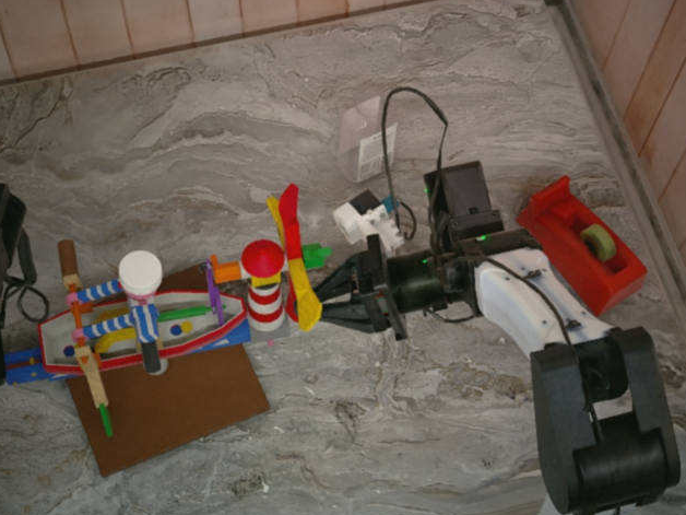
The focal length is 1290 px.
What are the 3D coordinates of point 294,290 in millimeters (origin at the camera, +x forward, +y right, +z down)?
(1269, -48, 32)

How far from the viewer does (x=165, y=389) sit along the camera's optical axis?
138.5 cm

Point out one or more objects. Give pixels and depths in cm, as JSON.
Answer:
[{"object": "dark cylinder", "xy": [152, 358], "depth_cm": 126.8}, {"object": "red blade", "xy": [293, 244], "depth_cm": 122.6}, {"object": "red tape dispenser", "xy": [626, 271], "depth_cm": 141.6}, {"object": "oar", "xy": [94, 379], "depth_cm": 127.9}, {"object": "lighthouse", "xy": [260, 258], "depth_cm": 122.2}, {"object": "yellow blade", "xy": [309, 307], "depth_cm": 119.7}]

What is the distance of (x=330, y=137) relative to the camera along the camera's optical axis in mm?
1549

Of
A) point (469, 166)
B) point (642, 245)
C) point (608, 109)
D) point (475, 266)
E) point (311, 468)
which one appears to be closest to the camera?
point (475, 266)

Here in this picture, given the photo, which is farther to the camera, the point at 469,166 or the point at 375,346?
the point at 375,346

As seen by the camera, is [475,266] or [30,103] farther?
[30,103]

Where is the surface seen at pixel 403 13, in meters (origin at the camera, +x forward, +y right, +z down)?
(1.636, 0.077, -0.309)

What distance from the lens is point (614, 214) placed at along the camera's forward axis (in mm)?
1515

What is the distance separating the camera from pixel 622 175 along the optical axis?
1.592 m

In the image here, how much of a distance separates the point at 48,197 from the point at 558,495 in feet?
2.531

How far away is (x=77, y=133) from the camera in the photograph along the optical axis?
153.9 centimetres

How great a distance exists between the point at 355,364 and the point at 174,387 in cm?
19.9

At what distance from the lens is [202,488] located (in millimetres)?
1349

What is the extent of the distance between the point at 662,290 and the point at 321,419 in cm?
41.9

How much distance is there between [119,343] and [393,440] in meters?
0.308

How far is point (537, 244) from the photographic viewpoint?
113.2 cm

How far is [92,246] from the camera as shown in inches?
57.97
